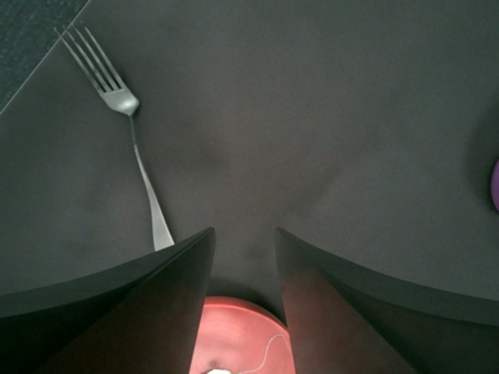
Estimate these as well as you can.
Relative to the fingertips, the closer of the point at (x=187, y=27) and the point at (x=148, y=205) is the point at (x=148, y=205).
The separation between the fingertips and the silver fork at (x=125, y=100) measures 14 centimetres.
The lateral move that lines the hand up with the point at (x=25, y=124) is 18 centimetres to the left.
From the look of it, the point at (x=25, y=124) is 16 centimetres from the camera.
